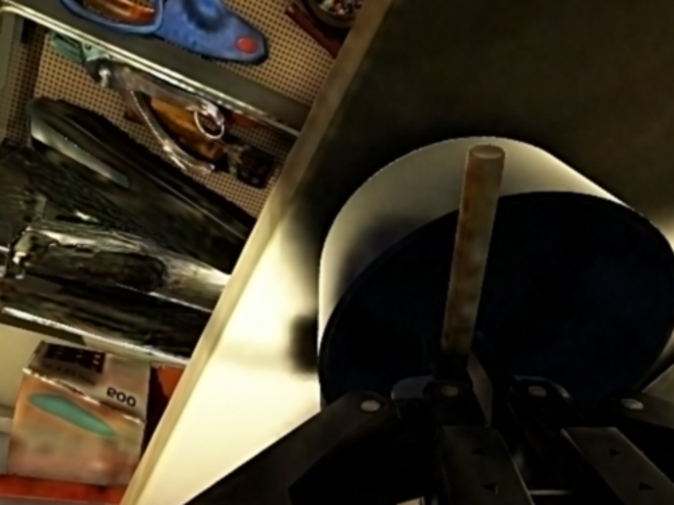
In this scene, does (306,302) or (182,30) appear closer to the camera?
(306,302)

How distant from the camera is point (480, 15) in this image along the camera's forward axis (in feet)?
0.496

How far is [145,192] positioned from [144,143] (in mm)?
43

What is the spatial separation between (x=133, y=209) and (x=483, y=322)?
24.6cm

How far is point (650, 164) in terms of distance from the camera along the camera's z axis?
0.186m

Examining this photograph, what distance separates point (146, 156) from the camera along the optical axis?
1.219 feet

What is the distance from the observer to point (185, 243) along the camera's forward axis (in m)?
0.364

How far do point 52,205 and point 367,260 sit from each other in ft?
0.981

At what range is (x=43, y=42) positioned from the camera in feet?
1.061

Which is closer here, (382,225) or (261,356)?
(382,225)

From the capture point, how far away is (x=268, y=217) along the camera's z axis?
201mm

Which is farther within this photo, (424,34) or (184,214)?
(184,214)

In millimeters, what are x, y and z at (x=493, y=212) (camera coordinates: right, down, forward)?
(35, -9, 120)

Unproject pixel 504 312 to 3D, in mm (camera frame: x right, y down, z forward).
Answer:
(66, 24, 213)

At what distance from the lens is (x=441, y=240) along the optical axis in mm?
189

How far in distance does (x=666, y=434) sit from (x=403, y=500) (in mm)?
54

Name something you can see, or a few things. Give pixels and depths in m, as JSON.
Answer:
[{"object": "dark stapler", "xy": [184, 219], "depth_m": 0.351}, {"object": "blue scissors", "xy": [180, 15], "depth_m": 0.301}, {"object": "small pinkish-orange box", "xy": [69, 406], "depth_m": 0.396}, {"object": "mottled stick", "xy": [472, 239], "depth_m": 0.123}]

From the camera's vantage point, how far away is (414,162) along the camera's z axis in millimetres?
159
